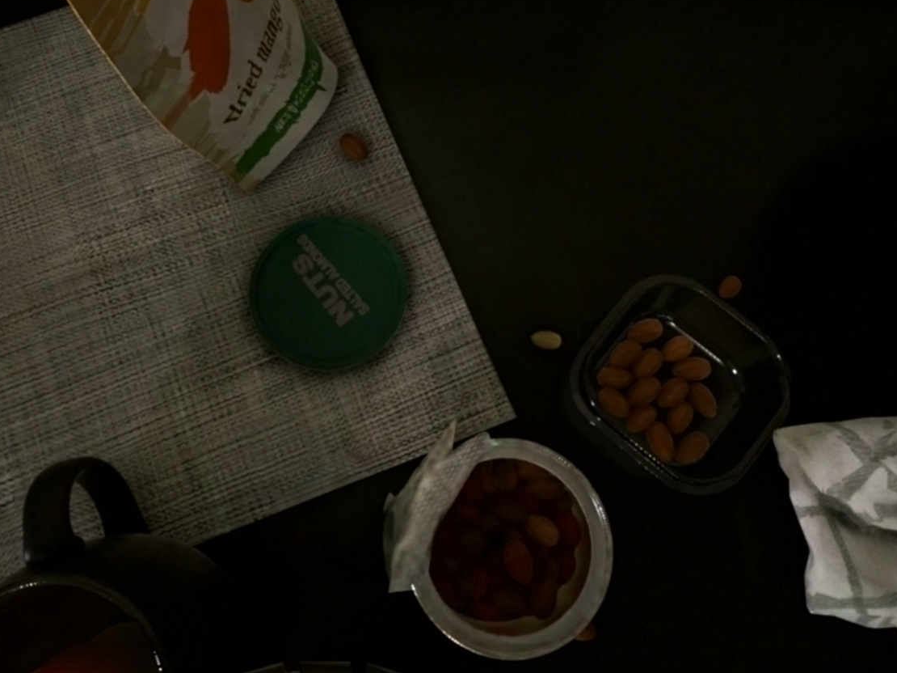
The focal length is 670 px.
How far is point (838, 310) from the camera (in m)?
0.364
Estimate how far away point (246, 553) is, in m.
0.337
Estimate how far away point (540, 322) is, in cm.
36.4
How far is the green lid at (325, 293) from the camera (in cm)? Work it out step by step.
True size ≈ 8.5 cm
Edges: (248, 293), (407, 293)
Size in pixels = 407 − 248 = 159 px
Depth = focal length × true size ÷ size in pixels = 670 × 8.5 ÷ 159 = 35.8 cm
